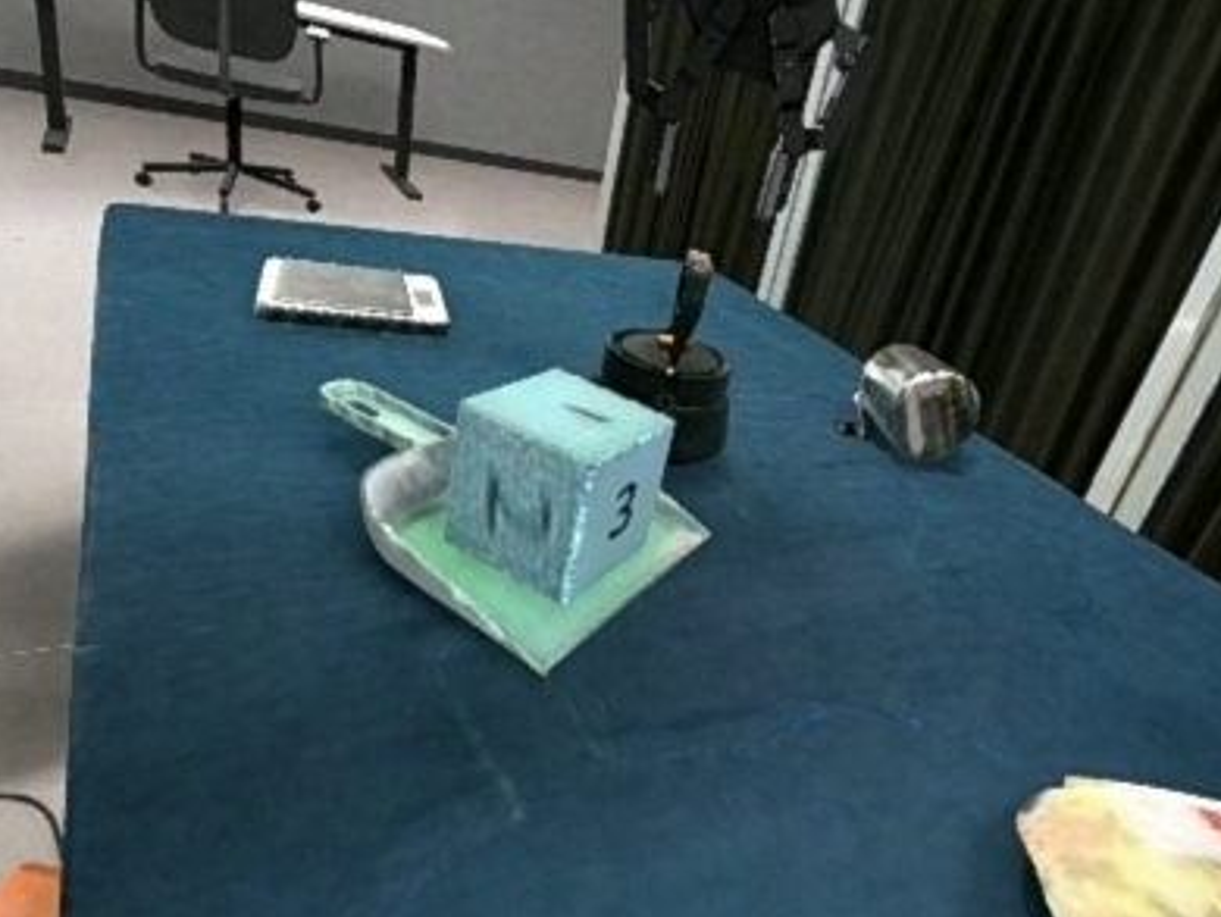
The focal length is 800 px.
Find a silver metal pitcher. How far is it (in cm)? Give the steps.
Position in the image: (928, 408)
Edge pixels: (859, 382), (970, 437)
Size in the image = sqrt((970 - 859)**2 + (437 - 382)**2) = 124 px
Real size ~ 9.5 cm
Depth = focal length * real size / size in the image = 800 * 9.5 / 124 = 61.3 cm
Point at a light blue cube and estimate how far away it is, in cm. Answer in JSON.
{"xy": [515, 489], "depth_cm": 33.0}
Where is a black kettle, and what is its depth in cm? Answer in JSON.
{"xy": [693, 445], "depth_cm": 46.9}
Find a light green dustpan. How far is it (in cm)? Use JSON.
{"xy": [389, 496], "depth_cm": 36.0}
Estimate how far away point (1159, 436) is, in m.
0.743
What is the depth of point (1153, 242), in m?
0.742
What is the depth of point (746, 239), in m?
1.145
